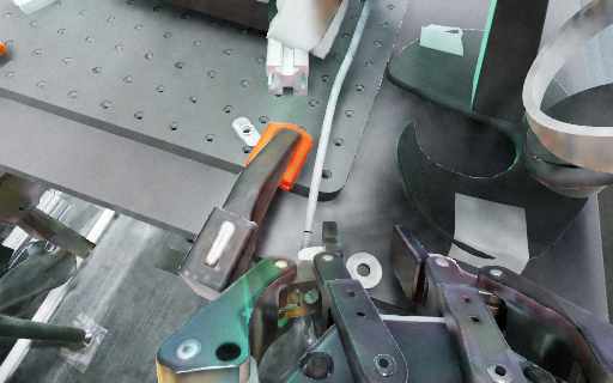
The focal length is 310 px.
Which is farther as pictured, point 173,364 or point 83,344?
point 83,344

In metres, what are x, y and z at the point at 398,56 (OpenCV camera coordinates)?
(0.071, -0.105, 0.245)

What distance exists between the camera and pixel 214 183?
19.5 cm

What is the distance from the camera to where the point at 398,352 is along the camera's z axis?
0.075m

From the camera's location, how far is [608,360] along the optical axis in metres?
0.079

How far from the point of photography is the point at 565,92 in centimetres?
23.2

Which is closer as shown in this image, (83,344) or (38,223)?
(38,223)

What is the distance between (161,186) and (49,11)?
192 millimetres

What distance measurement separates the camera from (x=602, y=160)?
0.107 m

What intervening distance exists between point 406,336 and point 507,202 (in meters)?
0.138

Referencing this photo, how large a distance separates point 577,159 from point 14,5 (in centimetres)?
38.8

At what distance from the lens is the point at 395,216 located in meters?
0.188

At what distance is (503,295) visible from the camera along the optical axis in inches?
4.37

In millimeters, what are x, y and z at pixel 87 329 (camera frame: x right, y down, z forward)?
(-636, 403, 916)

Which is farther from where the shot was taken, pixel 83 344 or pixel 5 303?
pixel 83 344

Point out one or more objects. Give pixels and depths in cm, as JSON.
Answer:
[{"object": "white ring", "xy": [583, 156], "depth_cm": 11.1}, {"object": "white oblong plate", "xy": [241, 122], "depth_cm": 19.9}]

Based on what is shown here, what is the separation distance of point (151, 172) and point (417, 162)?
0.549ft

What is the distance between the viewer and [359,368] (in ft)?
0.233
